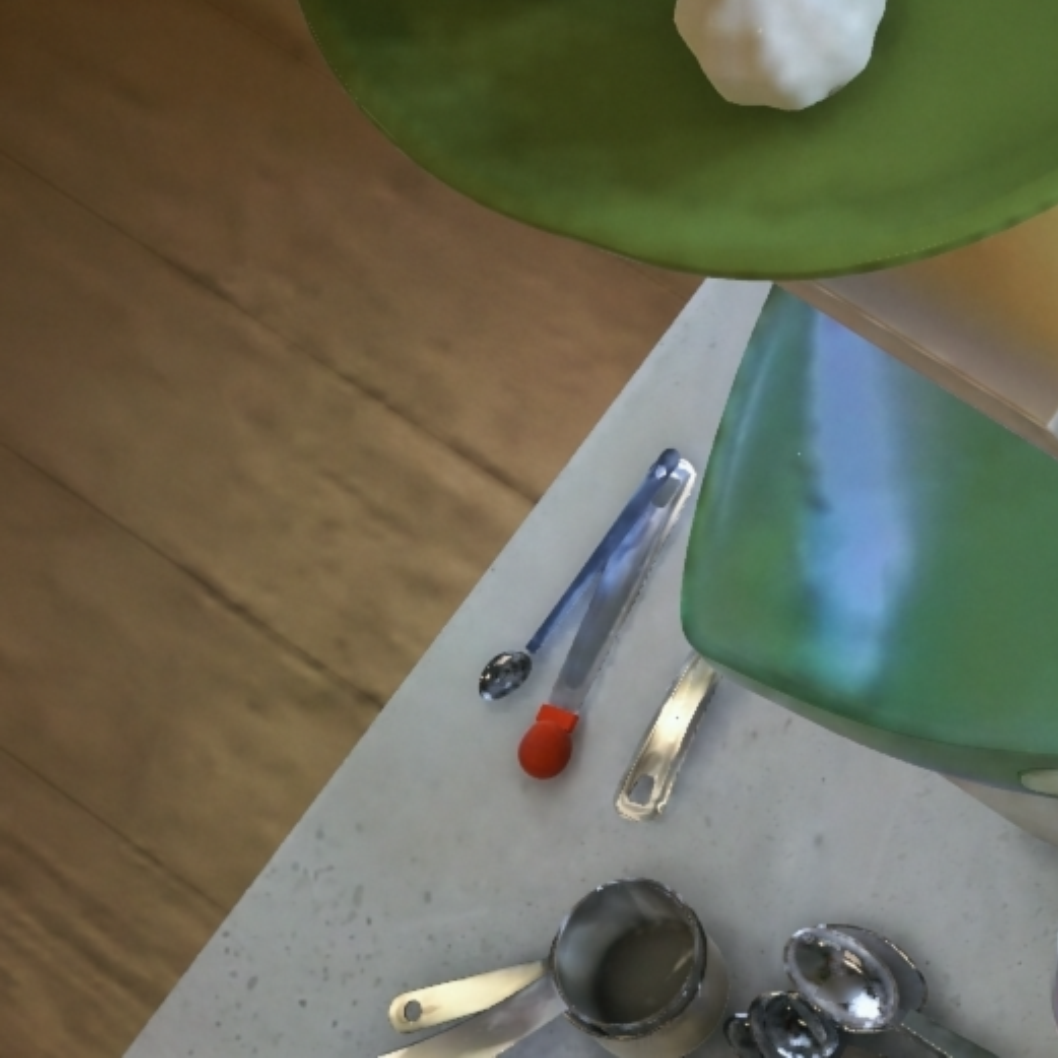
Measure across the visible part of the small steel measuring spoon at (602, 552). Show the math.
Actual span: about 8.9 cm
Opposite edges: (532, 653), (675, 450)
Span in the image = sqrt((675 - 532)^2 + (653 - 450)^2) = 248 px
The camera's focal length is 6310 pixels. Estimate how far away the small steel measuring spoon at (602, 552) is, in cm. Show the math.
Depth = focal length * actual span / span in the image = 6310 * 8.9 / 248 = 226.4 cm
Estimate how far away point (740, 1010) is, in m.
2.168
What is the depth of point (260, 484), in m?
3.418
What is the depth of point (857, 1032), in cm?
213.7
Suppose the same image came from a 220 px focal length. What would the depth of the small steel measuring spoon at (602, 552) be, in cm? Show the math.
Depth = focal length * actual span / span in the image = 220 * 8.9 / 248 = 7.9 cm
